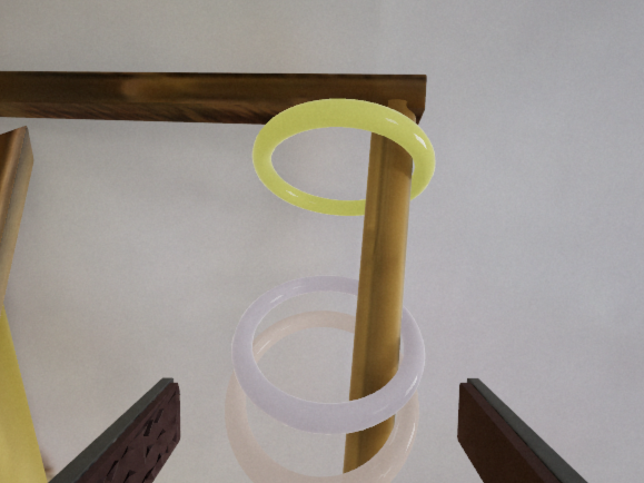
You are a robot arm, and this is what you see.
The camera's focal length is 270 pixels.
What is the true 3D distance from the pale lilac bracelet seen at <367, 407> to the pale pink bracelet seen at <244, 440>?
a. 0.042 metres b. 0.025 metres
a
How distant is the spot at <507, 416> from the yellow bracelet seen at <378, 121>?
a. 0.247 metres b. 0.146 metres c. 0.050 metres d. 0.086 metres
d
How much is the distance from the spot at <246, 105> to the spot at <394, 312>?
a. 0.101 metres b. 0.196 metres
a
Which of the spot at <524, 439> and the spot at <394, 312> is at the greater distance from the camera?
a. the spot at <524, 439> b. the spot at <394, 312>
b
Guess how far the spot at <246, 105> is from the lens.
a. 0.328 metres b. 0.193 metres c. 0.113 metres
c
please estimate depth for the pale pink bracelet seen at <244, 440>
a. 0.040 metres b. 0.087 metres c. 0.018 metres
b
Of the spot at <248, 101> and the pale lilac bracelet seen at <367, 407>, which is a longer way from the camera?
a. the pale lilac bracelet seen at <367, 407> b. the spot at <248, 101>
b
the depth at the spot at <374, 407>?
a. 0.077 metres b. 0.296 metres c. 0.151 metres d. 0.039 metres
a
